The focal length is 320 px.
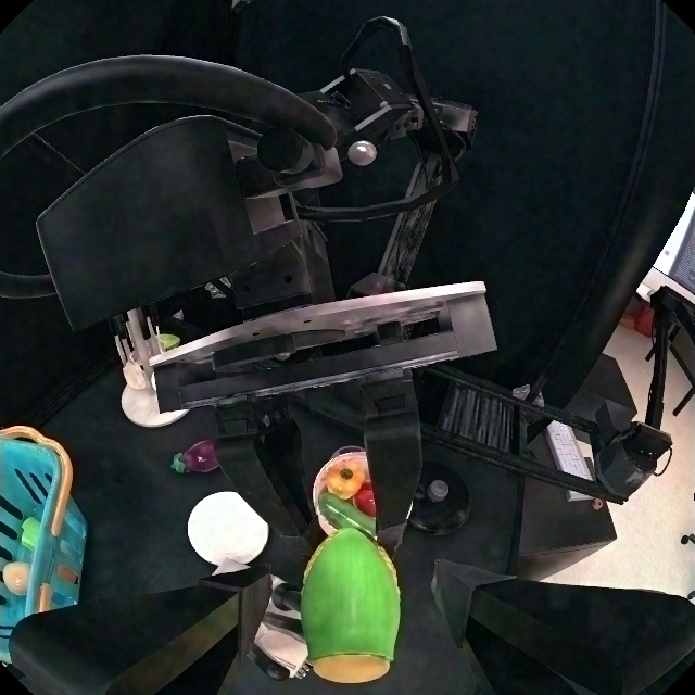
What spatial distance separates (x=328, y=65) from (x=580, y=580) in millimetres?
1835

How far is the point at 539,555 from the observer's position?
1.897ft

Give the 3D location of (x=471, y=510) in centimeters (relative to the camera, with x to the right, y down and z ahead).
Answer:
(17.5, 23.1, 39.2)

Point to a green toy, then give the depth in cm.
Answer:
(341,609), 8.0 cm

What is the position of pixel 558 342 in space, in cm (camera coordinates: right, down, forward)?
(36.4, -0.8, 47.5)

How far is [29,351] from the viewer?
0.334 metres

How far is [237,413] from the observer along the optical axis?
124mm

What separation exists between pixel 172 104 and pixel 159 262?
0.633 metres

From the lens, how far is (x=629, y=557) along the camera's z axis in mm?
896

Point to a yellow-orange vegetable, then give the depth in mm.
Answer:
(343, 485), 353 mm

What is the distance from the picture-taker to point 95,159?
0.330 metres

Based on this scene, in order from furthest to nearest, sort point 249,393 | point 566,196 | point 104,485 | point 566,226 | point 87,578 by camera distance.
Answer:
point 566,226, point 566,196, point 104,485, point 87,578, point 249,393

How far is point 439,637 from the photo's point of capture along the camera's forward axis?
250 mm

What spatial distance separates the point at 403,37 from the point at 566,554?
1006mm

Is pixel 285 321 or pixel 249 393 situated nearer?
pixel 285 321

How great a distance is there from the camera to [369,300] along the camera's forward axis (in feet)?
0.344

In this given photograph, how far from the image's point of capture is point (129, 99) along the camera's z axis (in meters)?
0.019

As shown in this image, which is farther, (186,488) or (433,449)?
(433,449)

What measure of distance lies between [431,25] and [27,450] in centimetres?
77.9
